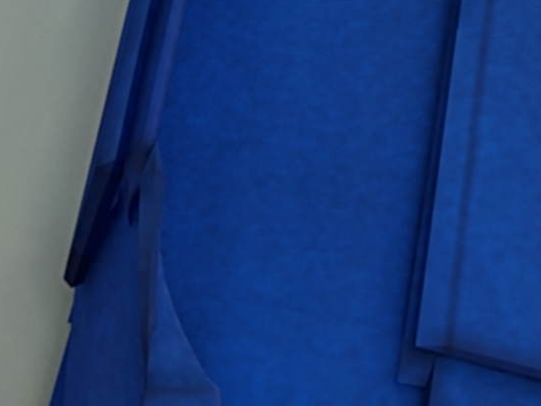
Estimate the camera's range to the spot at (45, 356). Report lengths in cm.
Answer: 20.1 centimetres.
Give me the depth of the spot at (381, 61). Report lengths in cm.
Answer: 20.9 centimetres.
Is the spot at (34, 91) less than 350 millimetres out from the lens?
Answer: Yes.
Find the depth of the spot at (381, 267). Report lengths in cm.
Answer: 18.9 centimetres.
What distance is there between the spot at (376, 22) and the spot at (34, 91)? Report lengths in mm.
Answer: 91 millimetres.
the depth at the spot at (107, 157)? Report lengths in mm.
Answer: 132 millimetres.
